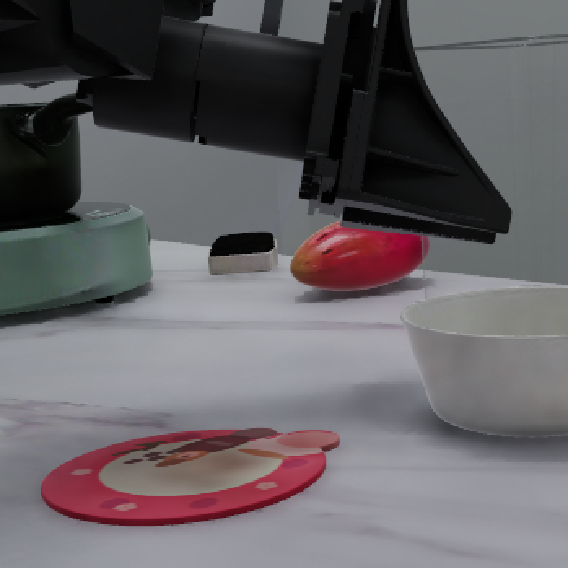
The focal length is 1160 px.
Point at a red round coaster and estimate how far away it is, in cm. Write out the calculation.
Pixel: (223, 463)
Endpoints: (40, 492), (326, 463)
Apparent size = √((326 − 40)² + (492 − 463)²) = 287 px
True size ≈ 11.4 cm
Depth = focal length × true size ÷ apparent size = 1160 × 11.4 ÷ 287 = 46.1 cm
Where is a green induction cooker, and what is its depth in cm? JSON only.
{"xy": [12, 279], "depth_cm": 82.5}
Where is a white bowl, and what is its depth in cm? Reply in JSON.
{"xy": [489, 365], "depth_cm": 48.1}
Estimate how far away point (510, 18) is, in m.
1.746
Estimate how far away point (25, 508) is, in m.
0.448
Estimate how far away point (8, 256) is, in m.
0.822
